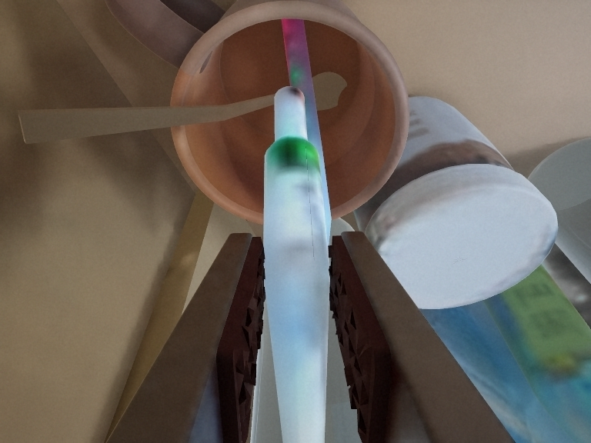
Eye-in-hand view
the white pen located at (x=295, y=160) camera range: 3.3in
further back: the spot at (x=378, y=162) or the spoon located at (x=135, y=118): the spot at (x=378, y=162)
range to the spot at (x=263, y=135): 8.2in
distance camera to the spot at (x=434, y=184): 5.2in
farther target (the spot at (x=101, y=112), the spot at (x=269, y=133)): the spot at (x=269, y=133)
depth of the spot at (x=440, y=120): 6.6in
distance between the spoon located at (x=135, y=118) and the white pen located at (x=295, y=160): 2.2in
